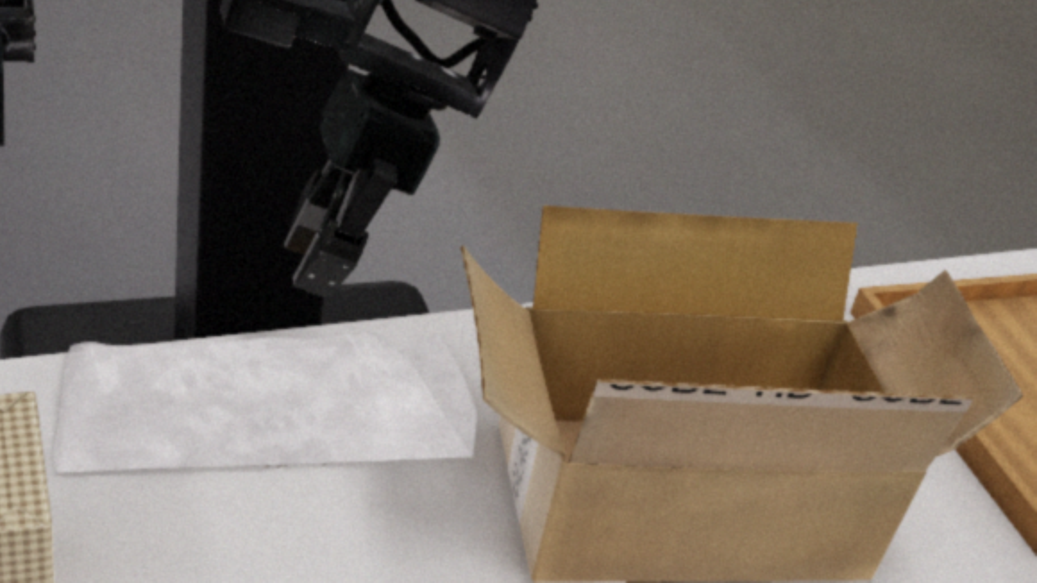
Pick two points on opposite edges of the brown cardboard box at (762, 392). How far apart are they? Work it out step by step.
True span ≈ 31.6 cm
Edges: (482, 395), (1020, 391)
Span in pixels = √((1020 − 482)² + (395 − 391)²) = 538 px
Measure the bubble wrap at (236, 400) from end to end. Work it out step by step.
True span ≈ 27.1 cm
Edges: (59, 407), (470, 392)
Span in pixels = √((470 − 59)² + (407 − 392)²) = 411 px
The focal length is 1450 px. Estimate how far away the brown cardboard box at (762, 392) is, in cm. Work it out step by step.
Depth = focal length × true span / span in pixels = 1450 × 31.6 / 538 = 85.2 cm
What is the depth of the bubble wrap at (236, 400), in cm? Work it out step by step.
Depth = focal length × true span / span in pixels = 1450 × 27.1 / 411 = 95.6 cm
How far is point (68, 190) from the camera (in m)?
2.486
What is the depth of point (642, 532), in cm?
85.0
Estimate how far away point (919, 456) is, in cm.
83.2
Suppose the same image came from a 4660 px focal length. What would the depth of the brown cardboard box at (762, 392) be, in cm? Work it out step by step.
Depth = focal length × true span / span in pixels = 4660 × 31.6 / 538 = 273.7 cm
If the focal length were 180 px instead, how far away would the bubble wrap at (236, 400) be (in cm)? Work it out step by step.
Depth = focal length × true span / span in pixels = 180 × 27.1 / 411 = 11.9 cm
